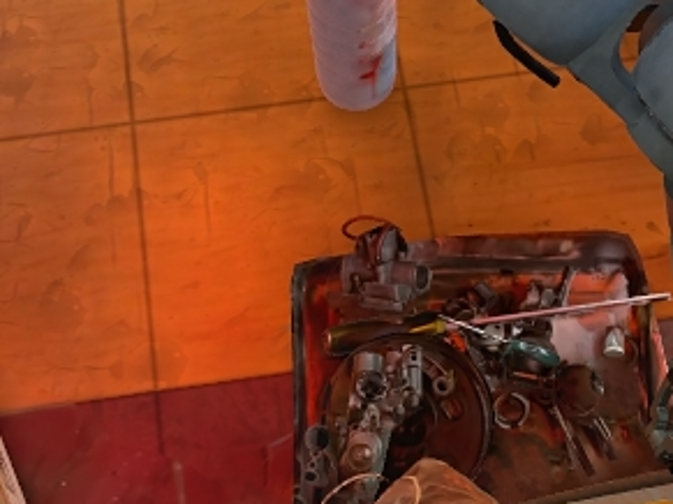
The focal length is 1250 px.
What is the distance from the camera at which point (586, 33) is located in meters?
0.582

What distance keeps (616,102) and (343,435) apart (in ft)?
1.856

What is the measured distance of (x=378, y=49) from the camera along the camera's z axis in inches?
46.02

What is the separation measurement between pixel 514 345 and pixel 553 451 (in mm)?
102

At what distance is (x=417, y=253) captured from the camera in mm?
1206

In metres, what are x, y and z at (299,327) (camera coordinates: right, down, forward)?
(-0.034, 0.069, 1.173)

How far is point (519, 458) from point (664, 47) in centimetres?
64.2

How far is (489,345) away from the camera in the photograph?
3.904 feet

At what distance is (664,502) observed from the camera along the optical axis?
850mm

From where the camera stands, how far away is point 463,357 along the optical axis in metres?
1.152

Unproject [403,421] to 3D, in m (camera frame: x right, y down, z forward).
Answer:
(0.062, 0.155, 1.163)

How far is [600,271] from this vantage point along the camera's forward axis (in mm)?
1216

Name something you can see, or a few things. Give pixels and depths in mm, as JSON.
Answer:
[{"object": "translucent plastic bottle", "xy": [343, 65], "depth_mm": 1186}]

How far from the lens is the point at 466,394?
3.793 ft
